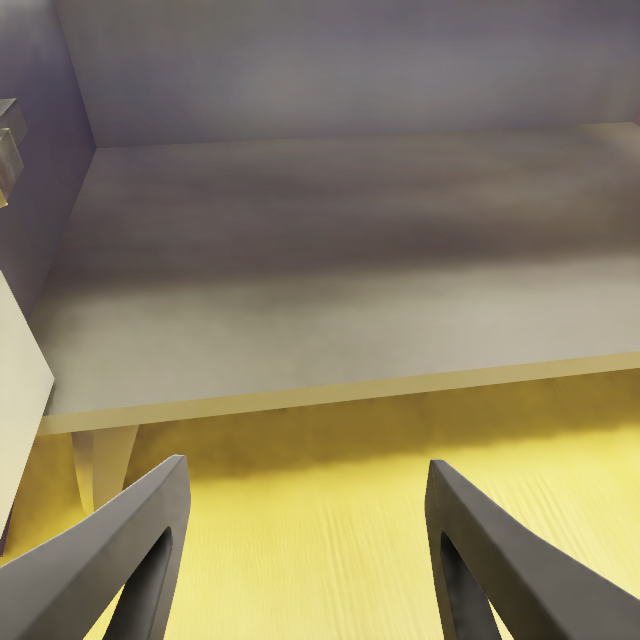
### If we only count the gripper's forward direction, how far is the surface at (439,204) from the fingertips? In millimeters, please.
301 mm in the pointing direction.

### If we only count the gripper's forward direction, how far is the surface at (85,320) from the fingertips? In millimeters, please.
173 mm in the pointing direction.

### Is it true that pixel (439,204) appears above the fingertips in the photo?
Yep.

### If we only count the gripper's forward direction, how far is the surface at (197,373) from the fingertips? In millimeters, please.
136 mm in the pointing direction.

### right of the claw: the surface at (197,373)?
nope

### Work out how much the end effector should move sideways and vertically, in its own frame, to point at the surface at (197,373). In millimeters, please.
It's 59 mm left and 55 mm down.

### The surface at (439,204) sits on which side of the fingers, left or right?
Should be right.

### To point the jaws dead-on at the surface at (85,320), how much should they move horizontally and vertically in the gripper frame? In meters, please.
Shift 0.129 m left and 0.043 m down.

